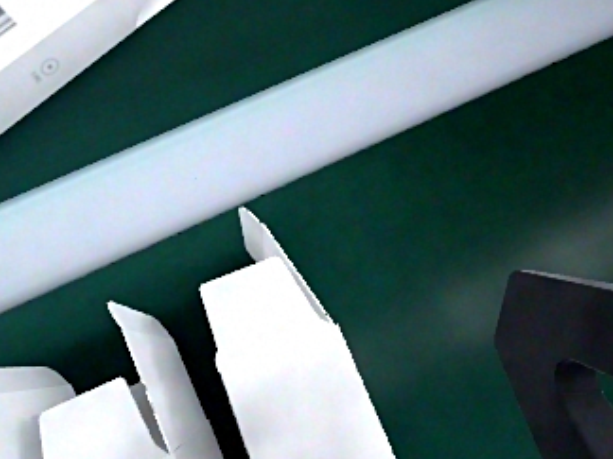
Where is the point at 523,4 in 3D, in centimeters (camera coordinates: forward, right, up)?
(21.4, 9.4, 10.1)

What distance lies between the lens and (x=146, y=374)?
0.106 metres

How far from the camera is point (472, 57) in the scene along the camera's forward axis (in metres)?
0.205

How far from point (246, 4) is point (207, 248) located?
0.126 metres

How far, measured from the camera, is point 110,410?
10.2 cm

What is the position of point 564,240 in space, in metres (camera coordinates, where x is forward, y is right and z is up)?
(0.186, 0.097, -0.004)

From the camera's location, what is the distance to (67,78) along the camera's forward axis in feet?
0.643

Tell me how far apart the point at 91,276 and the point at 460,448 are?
0.477 ft

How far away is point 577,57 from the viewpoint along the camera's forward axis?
0.210m

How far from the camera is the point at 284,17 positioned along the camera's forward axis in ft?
0.717

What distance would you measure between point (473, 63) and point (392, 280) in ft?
0.337

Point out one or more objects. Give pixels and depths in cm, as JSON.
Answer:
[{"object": "white box", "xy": [290, 356], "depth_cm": 10.6}]

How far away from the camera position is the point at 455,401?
16.6 centimetres

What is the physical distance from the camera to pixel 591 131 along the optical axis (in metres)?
0.201

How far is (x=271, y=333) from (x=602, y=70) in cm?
19.2

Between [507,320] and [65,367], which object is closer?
[507,320]

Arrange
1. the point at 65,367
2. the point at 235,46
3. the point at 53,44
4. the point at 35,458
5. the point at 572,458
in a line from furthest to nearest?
1. the point at 235,46
2. the point at 53,44
3. the point at 65,367
4. the point at 35,458
5. the point at 572,458

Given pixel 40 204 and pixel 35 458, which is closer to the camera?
pixel 35 458
